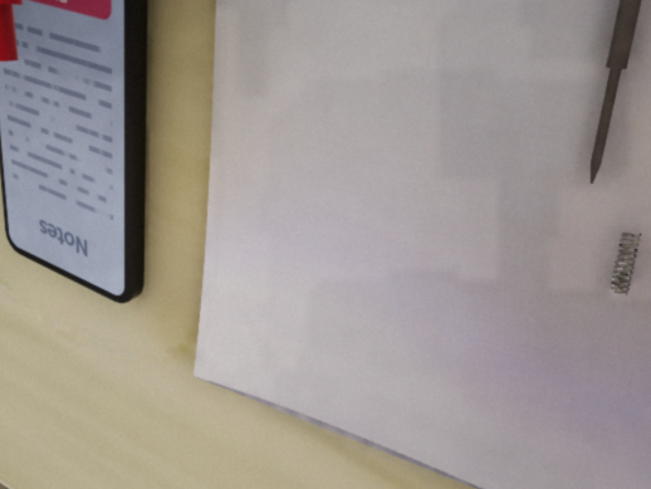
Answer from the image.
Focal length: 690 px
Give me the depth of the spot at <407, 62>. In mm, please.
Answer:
183
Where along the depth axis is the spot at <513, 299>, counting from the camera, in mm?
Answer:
190
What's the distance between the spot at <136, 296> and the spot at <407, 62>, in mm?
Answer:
144
